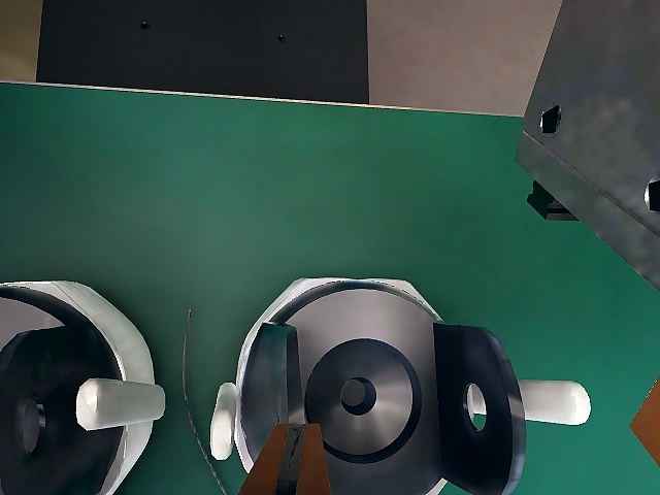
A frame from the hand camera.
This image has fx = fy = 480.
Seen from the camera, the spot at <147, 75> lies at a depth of 68 cm.
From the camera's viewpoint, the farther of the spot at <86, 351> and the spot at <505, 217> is the spot at <505, 217>.
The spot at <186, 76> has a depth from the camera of 69 cm.
